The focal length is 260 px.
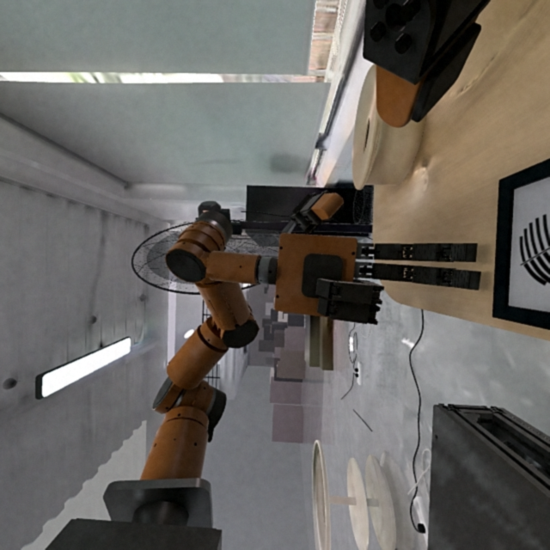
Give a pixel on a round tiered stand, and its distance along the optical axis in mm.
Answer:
(365, 503), 1463 mm

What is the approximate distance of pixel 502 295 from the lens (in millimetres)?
277

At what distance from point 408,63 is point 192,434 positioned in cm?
75.7

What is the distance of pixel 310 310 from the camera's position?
0.403 meters

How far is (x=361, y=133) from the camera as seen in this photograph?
0.582 m

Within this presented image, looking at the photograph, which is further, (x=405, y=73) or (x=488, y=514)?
(x=488, y=514)

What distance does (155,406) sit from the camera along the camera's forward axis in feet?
2.325

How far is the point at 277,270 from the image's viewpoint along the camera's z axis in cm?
41.0

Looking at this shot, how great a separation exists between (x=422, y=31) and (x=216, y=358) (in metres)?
0.716

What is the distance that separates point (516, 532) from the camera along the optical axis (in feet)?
1.094

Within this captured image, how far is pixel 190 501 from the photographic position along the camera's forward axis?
51.5 centimetres

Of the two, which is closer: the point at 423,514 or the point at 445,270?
the point at 445,270

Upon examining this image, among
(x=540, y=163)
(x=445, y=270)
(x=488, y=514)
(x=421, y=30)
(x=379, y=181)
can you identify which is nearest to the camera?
(x=421, y=30)

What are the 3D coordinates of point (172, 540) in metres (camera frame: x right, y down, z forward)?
(-0.167, 0.432, 0.418)

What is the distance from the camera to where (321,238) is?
1.287 ft

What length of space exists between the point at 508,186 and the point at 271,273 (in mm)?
301

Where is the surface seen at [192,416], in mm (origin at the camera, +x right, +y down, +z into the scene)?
(-217, 371, 675)
